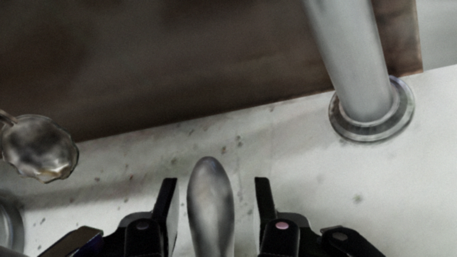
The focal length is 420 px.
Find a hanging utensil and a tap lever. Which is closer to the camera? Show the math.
Hanging utensil: at (44, 140), depth ~ 22.1 cm
Tap lever: at (215, 220), depth ~ 17.2 cm
Comparison: 17.2 < 22.1
Closer to the camera: tap lever
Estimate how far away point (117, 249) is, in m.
0.141
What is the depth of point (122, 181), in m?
0.288
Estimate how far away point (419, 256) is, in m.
0.187
